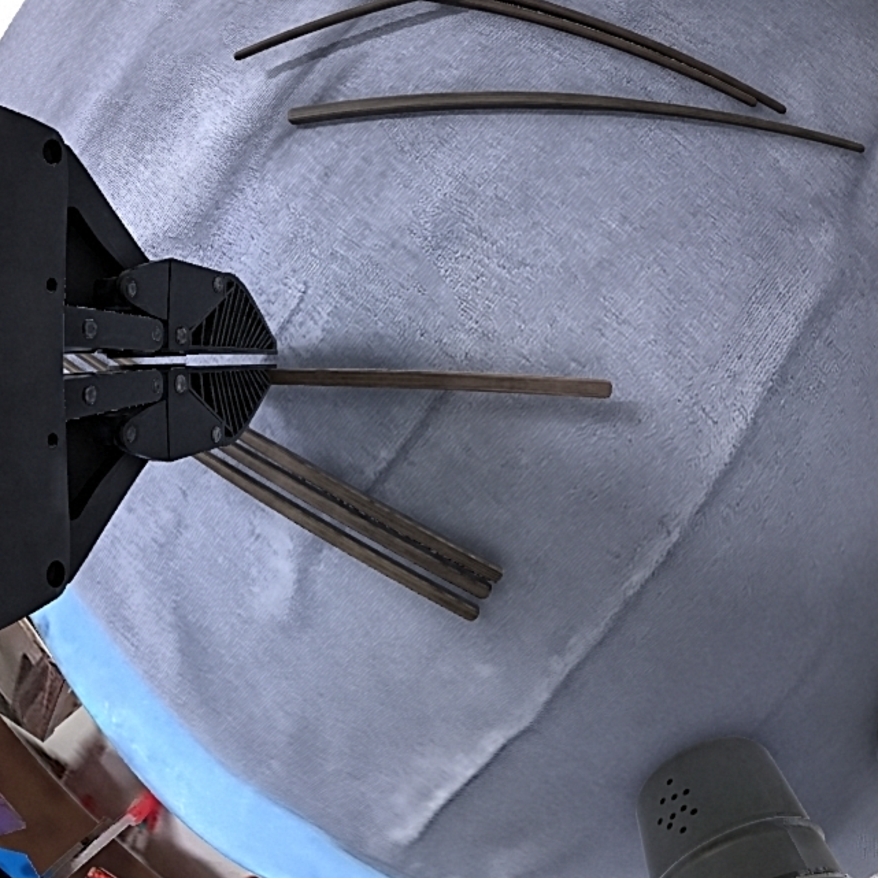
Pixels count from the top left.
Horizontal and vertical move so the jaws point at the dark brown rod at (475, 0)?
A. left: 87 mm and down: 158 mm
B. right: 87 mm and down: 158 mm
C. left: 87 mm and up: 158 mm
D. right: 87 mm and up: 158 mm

D. right: 87 mm and up: 158 mm

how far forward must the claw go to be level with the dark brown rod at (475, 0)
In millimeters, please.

11 mm

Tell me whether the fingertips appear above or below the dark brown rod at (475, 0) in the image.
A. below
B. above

A. below

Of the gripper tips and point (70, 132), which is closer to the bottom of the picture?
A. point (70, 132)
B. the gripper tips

B. the gripper tips

